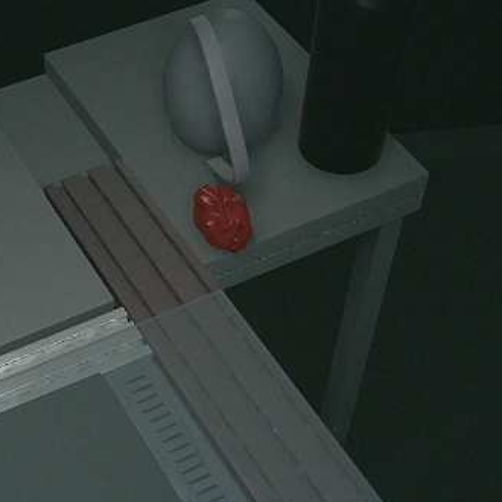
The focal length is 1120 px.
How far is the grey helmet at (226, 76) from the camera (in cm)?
112.8
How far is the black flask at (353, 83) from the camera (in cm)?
107.1
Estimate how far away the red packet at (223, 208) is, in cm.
106.8
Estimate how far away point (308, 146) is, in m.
1.138
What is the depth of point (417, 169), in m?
1.145
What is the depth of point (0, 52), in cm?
197.7
